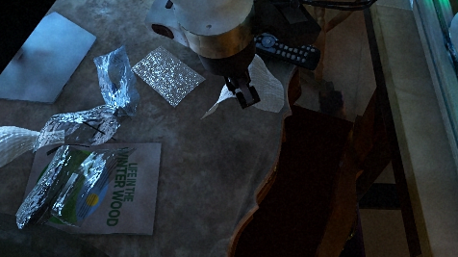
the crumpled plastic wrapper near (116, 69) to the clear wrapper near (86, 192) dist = 24.6 centimetres
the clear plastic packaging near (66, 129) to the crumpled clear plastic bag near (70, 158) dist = 5.3 centimetres
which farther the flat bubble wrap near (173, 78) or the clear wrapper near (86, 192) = the flat bubble wrap
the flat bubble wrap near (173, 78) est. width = 7.8 centimetres
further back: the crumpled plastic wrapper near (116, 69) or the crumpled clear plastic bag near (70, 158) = the crumpled plastic wrapper
